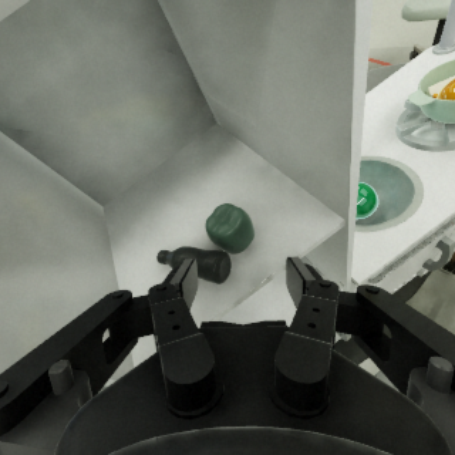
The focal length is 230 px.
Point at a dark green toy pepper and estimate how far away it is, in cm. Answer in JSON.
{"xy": [222, 223], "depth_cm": 21.4}
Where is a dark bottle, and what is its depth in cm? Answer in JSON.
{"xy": [216, 268], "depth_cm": 20.2}
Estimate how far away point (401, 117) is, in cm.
43.3
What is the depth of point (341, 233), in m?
0.24
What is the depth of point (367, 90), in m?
0.73
